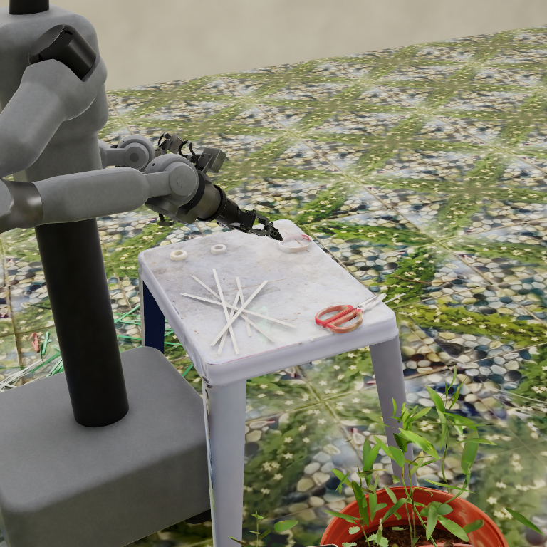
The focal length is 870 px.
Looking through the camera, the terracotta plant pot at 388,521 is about 174 centimetres away.
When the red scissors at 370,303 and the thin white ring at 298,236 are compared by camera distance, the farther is the thin white ring.
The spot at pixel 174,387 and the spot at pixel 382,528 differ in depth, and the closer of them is the spot at pixel 382,528.
